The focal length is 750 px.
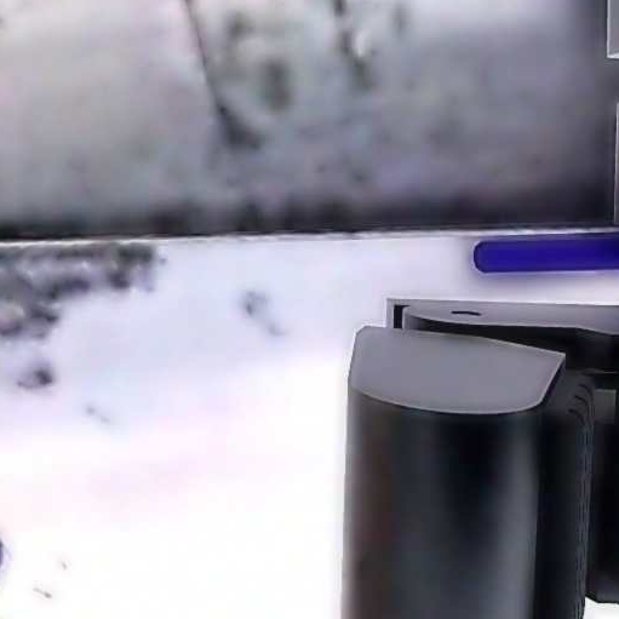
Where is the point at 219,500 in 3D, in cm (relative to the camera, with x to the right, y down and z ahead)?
(-2.0, 4.1, 16.8)

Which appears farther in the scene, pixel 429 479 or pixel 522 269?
pixel 522 269

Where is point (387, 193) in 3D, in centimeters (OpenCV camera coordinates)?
(1.6, -2.4, 15.3)

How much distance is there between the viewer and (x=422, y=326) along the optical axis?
0.245 feet

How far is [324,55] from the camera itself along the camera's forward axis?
138mm

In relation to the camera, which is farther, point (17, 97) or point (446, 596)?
point (17, 97)

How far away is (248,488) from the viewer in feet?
0.551

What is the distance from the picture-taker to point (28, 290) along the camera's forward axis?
0.143 meters

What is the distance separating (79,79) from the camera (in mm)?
134

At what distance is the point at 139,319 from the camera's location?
0.487 ft

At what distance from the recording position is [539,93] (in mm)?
148

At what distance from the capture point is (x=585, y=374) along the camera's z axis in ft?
0.210

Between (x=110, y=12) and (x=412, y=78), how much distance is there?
0.059m

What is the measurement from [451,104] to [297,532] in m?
0.098

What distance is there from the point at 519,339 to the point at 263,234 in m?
0.083

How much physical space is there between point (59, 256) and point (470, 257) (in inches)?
3.19
